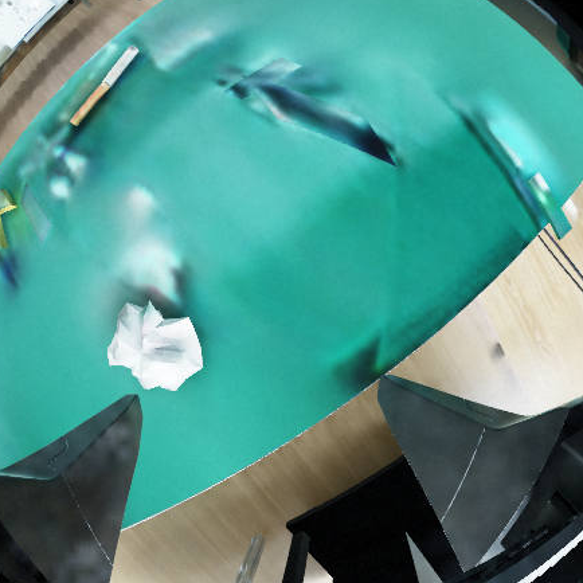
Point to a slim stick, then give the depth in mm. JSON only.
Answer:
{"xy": [118, 66], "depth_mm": 292}

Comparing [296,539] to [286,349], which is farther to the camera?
[296,539]

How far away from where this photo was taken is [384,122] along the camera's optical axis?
0.267m

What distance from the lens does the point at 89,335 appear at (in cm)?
28.4

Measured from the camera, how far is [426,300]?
9.98 inches

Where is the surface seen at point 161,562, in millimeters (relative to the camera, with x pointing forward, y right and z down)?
(966, -525, 1185)

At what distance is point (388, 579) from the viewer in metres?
0.600

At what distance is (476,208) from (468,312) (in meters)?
0.784

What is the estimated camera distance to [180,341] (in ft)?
0.811

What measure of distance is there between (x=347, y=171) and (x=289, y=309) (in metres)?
0.131

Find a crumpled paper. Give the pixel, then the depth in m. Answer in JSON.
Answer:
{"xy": [171, 351], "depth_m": 0.236}

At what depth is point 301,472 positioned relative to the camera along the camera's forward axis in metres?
0.941

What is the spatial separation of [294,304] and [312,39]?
289 mm

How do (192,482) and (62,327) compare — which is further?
(62,327)

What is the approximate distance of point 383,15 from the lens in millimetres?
275

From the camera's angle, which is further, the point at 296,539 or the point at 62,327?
the point at 296,539

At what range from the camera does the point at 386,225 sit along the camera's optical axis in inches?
10.27

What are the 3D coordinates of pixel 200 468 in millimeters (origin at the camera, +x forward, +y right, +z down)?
(263, -82, 167)

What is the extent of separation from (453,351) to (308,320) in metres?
0.836
